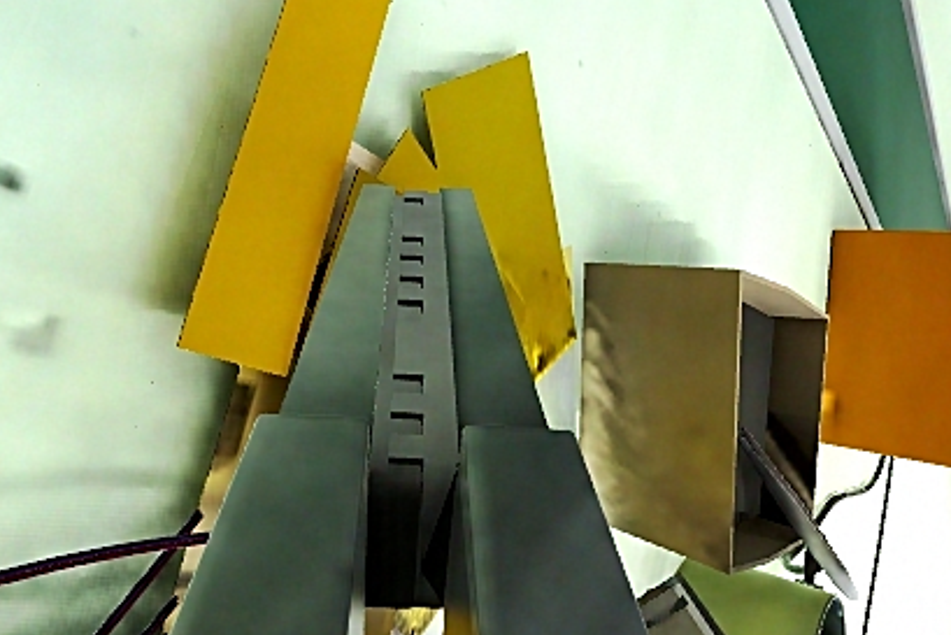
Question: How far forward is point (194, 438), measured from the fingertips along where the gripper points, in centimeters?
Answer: 3.6 centimetres.

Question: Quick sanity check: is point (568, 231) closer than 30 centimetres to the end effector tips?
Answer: Yes.

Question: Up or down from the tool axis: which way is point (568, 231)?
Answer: Down.

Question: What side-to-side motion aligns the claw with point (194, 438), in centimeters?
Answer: 4.3 centimetres to the left.

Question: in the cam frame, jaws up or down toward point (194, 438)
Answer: Down.

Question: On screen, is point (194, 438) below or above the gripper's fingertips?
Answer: Below.

